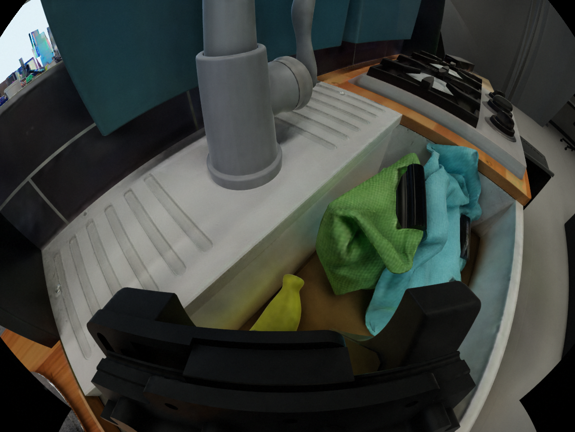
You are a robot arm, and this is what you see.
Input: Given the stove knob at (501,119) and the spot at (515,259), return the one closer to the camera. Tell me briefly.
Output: It looks like the spot at (515,259) is nearer.
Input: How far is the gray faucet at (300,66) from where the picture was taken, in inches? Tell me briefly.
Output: About 4.6 inches.
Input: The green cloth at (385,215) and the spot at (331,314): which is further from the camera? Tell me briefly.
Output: The spot at (331,314) is further.
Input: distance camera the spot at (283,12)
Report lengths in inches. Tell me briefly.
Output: I'd estimate 4.9 inches.
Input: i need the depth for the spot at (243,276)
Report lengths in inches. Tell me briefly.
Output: About 5.2 inches.
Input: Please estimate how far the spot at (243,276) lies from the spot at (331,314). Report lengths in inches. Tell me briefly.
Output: Close to 3.5 inches.
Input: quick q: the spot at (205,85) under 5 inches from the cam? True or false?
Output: true
